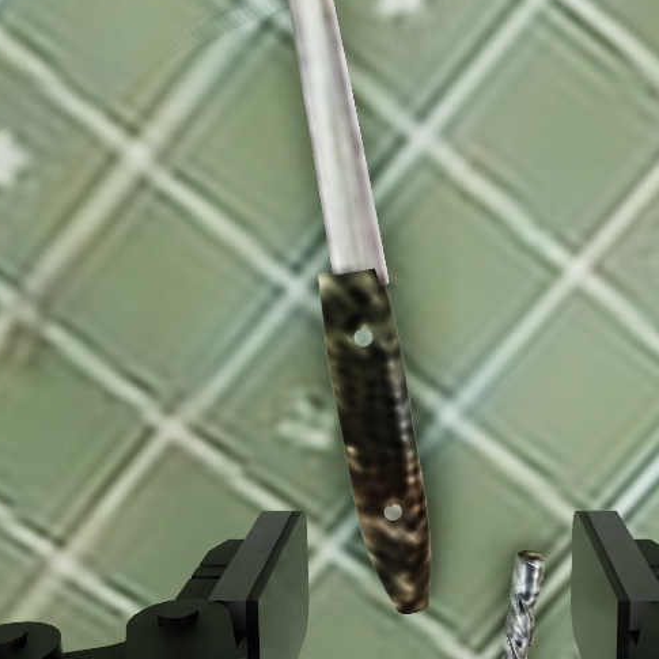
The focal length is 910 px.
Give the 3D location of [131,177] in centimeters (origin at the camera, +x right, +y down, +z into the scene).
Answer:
(-4.7, -3.7, 22.9)

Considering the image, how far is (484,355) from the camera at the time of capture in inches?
8.89

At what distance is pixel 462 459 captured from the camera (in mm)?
230

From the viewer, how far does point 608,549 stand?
0.423ft

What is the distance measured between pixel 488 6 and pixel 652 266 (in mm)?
74

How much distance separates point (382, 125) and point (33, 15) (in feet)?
0.283

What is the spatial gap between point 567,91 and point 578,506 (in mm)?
104

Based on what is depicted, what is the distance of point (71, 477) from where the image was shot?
24.3 cm

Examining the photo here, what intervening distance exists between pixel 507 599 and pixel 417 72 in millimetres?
136

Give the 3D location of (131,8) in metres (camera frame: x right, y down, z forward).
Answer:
(-0.046, -0.076, 0.223)

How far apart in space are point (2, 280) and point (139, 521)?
69 mm

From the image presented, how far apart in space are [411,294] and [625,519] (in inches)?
3.18

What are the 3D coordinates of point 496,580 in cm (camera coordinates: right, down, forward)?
(4.4, 6.6, 23.4)

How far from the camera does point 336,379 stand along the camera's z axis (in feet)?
0.706

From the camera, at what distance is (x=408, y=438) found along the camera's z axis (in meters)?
0.218

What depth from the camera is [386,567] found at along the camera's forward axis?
22.6 centimetres

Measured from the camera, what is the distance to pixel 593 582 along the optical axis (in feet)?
0.428

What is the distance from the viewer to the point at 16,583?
249 millimetres
